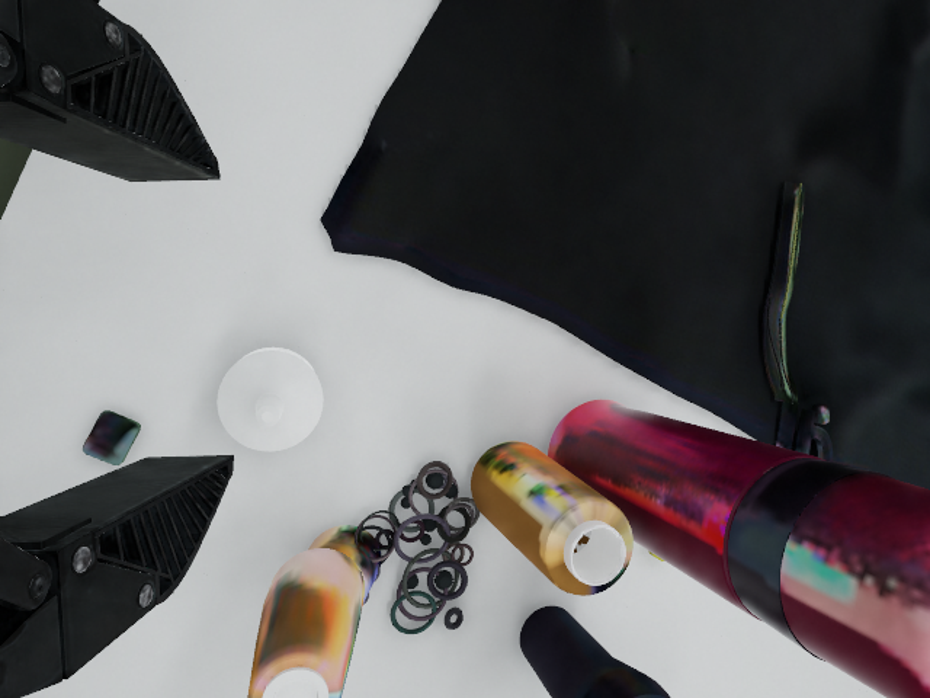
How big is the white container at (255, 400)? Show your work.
Real span ≈ 4.9 cm
Edges: (222, 423), (316, 376)
Span in pixels = √((316 − 222)² + (423 − 376)²) = 105 px
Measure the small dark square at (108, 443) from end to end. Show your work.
Real span ≈ 2.5 cm
Edges: (100, 460), (122, 416)
Span in pixels = √((122 − 100)² + (460 − 416)²) = 49 px
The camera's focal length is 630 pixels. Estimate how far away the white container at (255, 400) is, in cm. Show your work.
Depth = focal length × real span ÷ span in pixels = 630 × 4.9 ÷ 105 = 29.4 cm
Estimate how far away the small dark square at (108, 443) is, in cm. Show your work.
Depth = focal length × real span ÷ span in pixels = 630 × 2.5 ÷ 49 = 32.1 cm
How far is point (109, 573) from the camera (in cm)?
12.4
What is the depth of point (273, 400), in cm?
27.2
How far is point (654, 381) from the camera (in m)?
0.398
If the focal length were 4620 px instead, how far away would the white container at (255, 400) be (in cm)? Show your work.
Depth = focal length × real span ÷ span in pixels = 4620 × 4.9 ÷ 105 = 215.6 cm
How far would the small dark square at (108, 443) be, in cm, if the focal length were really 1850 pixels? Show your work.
Depth = focal length × real span ÷ span in pixels = 1850 × 2.5 ÷ 49 = 94.4 cm
